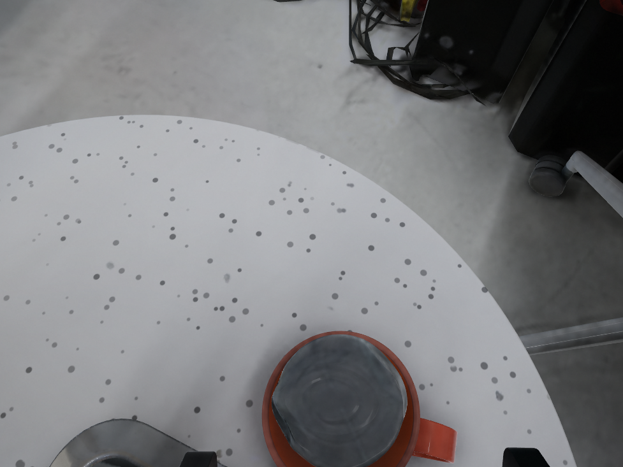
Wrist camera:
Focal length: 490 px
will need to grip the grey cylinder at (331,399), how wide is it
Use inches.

1.7 in

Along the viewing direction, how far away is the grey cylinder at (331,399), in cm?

15.9 cm

